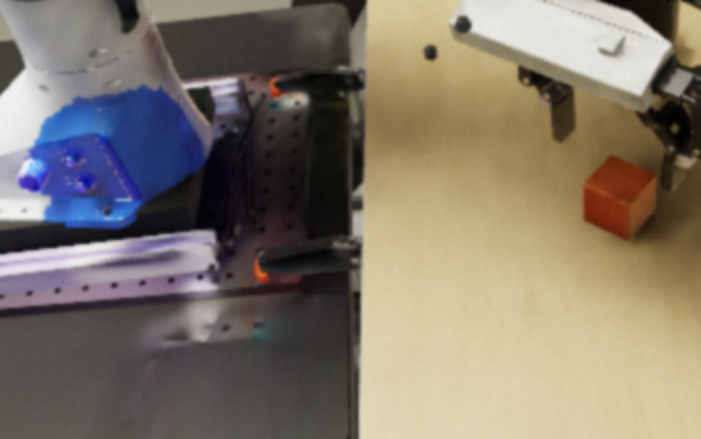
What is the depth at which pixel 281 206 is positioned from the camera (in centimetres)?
94.1

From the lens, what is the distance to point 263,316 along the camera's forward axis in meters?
0.869

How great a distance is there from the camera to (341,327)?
84.7 cm

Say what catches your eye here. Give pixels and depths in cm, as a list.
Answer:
- red block (622, 206): 71.9 cm

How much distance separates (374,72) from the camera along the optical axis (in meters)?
0.935

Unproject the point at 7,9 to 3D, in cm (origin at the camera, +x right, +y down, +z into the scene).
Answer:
(-26.5, -16.3, 78.9)

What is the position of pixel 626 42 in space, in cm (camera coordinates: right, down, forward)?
(15.0, -9.6, 53.4)

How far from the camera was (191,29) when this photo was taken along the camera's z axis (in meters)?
1.196

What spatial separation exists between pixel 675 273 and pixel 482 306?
0.139m

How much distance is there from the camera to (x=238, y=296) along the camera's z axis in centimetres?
88.9

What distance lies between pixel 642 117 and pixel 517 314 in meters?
0.164

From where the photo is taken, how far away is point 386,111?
2.928ft

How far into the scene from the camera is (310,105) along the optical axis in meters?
1.049

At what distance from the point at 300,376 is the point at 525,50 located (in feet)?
1.192

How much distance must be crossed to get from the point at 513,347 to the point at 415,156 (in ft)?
0.696
